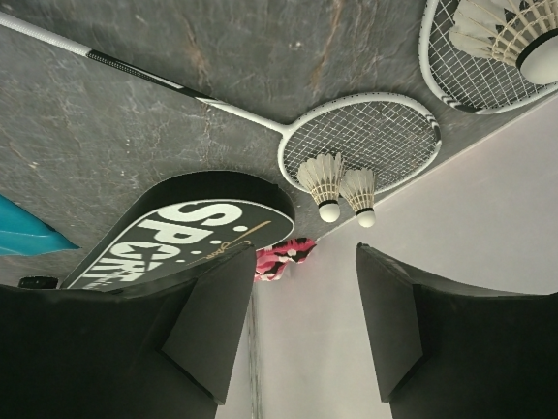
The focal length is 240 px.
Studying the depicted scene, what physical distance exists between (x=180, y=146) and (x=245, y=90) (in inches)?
4.25

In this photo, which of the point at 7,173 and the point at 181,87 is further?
the point at 7,173

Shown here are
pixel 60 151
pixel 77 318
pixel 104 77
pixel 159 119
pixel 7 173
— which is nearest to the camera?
pixel 77 318

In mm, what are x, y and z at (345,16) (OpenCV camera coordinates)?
(53, -146, 175)

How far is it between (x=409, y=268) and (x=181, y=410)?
0.257ft

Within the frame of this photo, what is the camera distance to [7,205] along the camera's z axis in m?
0.36

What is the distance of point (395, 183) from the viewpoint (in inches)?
15.39

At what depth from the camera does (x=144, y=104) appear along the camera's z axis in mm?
239

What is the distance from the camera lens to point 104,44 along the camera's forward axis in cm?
19.2

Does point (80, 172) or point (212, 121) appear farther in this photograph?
point (80, 172)

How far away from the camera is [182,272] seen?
3.25 inches

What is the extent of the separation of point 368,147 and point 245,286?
0.27m

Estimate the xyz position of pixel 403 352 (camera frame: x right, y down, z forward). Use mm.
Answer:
(37, 41, 64)

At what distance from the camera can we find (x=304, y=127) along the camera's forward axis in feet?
0.90

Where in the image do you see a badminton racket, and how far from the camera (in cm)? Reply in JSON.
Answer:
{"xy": [68, 44], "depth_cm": 17.9}

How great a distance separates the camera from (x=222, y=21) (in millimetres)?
179

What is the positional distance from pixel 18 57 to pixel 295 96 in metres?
0.20

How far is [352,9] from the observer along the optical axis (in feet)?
0.56
